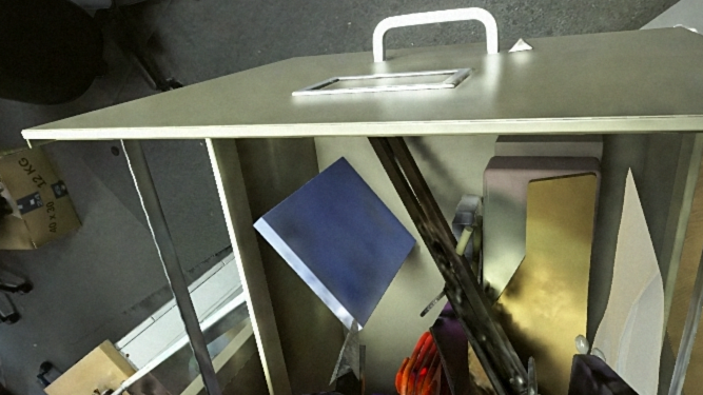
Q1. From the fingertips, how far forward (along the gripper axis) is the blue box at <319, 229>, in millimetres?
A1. approx. 269 millimetres

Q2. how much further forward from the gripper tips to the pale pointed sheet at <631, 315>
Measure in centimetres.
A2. approx. 10.4 centimetres

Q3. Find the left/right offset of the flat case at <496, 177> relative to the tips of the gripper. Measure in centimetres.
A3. right: 6.4 centimetres

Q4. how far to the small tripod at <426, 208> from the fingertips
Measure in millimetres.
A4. approx. 262 millimetres

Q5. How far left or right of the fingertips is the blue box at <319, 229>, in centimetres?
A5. left: 7.7 centimetres

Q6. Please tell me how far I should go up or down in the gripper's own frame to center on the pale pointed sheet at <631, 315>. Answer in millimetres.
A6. down: 22 millimetres

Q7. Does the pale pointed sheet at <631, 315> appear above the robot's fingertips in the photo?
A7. yes

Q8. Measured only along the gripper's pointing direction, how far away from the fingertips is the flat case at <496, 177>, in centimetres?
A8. approx. 21.0 centimetres

